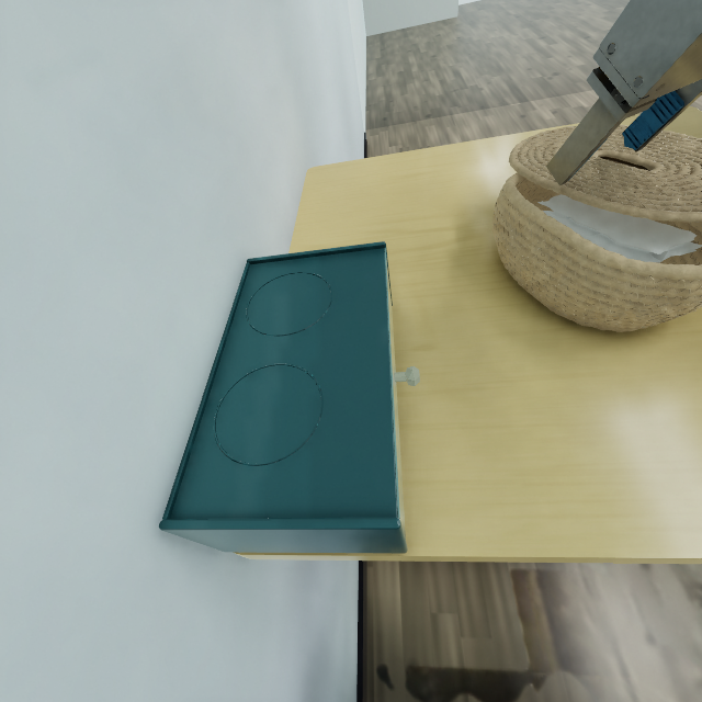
How far from the camera would you say the dark green box at pixel (320, 346) is? Round it.
27 centimetres
In this picture, how far from the camera is the surface at (657, 694)? Round it.
68 centimetres
I need to know which is nearer the camera, the surface at (214, 454) or the surface at (584, 299).
the surface at (214, 454)
I'm checking: the surface at (464, 372) further than 42 centimetres from the camera?
no
how far the dark green box at pixel (320, 346) from the surface at (657, 694)
Round it.
100 centimetres
Work out which of the surface at (268, 381) and the surface at (394, 657) is closer to the camera.
the surface at (268, 381)
i need the depth for the surface at (581, 464)
Round it.
26 centimetres
